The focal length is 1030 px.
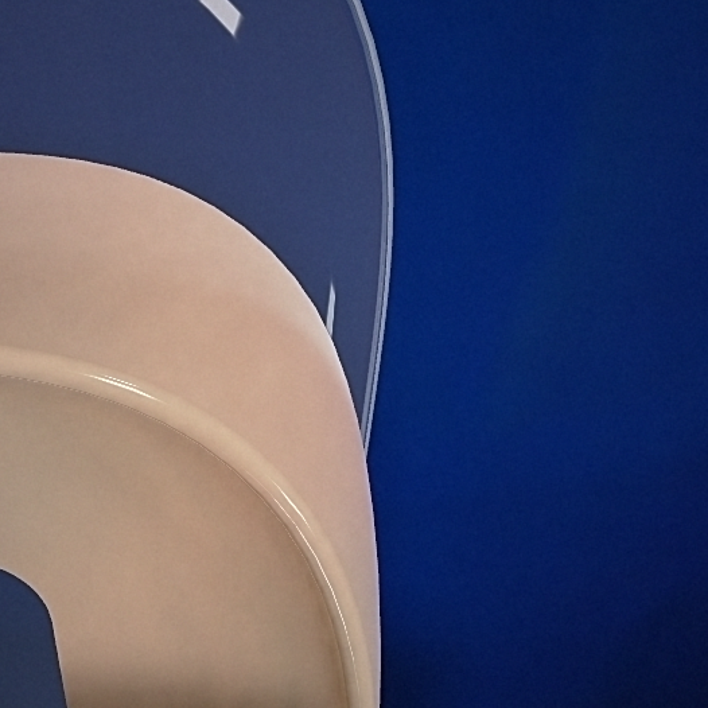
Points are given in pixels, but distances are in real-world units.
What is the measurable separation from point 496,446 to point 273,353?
0.06 m

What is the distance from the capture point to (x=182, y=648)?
11.9 centimetres

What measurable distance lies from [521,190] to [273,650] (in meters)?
0.06

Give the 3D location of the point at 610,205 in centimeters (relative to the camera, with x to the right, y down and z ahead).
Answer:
(3.2, -1.9, 13.3)

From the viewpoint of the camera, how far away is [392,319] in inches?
5.40

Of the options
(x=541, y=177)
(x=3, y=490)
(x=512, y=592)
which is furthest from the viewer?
(x=512, y=592)

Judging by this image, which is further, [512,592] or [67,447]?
[512,592]

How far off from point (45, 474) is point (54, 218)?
27 millimetres

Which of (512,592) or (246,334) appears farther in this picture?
(512,592)

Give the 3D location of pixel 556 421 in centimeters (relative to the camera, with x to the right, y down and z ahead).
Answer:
(2.8, 0.9, 14.4)

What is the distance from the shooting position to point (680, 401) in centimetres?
14.4

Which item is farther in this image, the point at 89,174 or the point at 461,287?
the point at 461,287

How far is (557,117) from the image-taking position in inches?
5.08

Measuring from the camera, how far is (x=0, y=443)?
4.01 inches

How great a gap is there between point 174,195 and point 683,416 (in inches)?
3.09

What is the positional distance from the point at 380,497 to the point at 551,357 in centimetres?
3.1

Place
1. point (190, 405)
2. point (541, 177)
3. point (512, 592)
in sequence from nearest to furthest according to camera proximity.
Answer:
1. point (190, 405)
2. point (541, 177)
3. point (512, 592)

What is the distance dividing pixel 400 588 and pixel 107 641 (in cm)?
4.9

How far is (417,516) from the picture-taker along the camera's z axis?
0.15 meters

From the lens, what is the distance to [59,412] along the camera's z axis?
0.320 feet

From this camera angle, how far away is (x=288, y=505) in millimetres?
89

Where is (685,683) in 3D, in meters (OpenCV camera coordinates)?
(0.052, 0.051, 0.162)

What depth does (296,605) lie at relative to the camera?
10.7 centimetres
